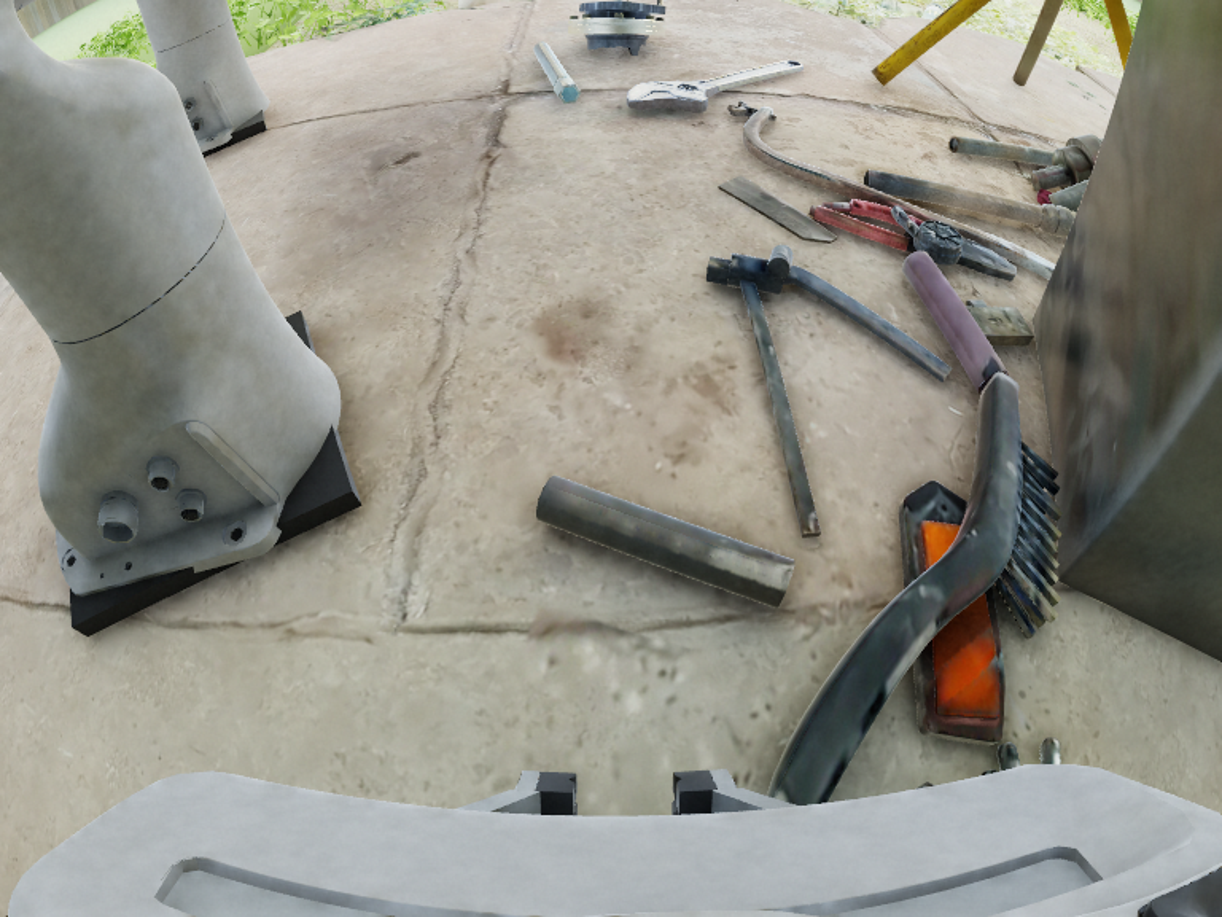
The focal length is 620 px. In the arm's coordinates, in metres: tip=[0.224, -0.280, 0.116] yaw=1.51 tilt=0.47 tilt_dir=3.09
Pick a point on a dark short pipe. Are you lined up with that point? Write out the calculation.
Dark short pipe: at (710, 564)
Spot straight below the gripper: (620, 809)
Offset right in the picture ≈ 0.041 m
Offset up in the picture ≈ 0.109 m
Picture right, in the arm's axes = (cos(yaw), sin(yaw)) = (cos(1.51), sin(1.51)) = (0.061, 0.998)
Picture up, in the arm's axes = (-sin(yaw), cos(yaw)) = (-0.998, 0.061)
Move = offset right · picture right + offset up · picture up = 0.041 · (0.061, 0.998) + 0.109 · (-0.998, 0.061) = (-0.106, 0.048) m
New position = tip + move = (0.224, -0.280) + (-0.106, 0.048) = (0.118, -0.232) m
Distance to move = √((-0.106)² + 0.048²) = 0.116 m
Lined up (within 0.02 m)? 0.116 ≥ 0.02, so no
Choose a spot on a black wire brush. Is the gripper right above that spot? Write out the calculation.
Black wire brush: at (858, 699)
Spot straight below the gripper: (620, 809)
Offset right in the picture ≈ 0.100 m
Offset up in the picture ≈ 0.038 m
Picture right, in the arm's axes = (cos(yaw), sin(yaw)) = (cos(1.51), sin(1.51)) = (0.061, 0.998)
Picture up, in the arm's axes = (-sin(yaw), cos(yaw)) = (-0.998, 0.061)
Move = offset right · picture right + offset up · picture up = 0.100 · (0.061, 0.998) + 0.038 · (-0.998, 0.061) = (-0.032, 0.102) m
New position = tip + move = (0.224, -0.280) + (-0.032, 0.102) = (0.192, -0.178) m
Distance to move = √((-0.032)² + 0.102²) = 0.107 m
Lined up (within 0.02 m)? 0.107 ≥ 0.02, so no
